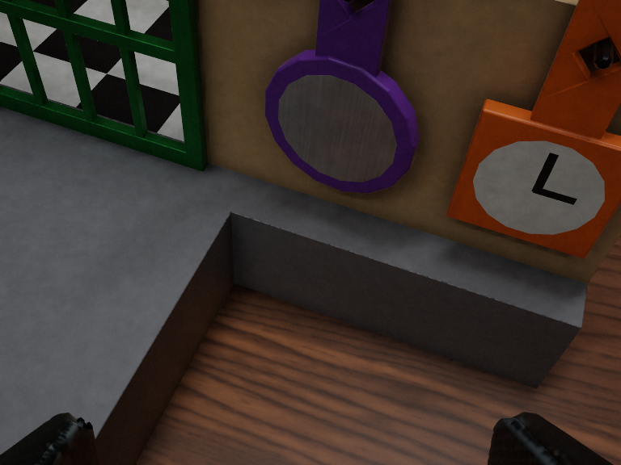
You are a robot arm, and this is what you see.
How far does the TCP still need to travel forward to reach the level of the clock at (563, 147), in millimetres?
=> About 124 mm
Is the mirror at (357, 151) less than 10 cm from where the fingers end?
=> No
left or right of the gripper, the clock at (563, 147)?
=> Right
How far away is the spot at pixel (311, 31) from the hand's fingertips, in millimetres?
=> About 163 mm
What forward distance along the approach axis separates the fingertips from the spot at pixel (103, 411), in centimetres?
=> About 10.1 cm
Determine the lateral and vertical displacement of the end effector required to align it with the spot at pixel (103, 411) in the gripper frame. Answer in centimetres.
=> Left: 6.5 cm and down: 8.1 cm
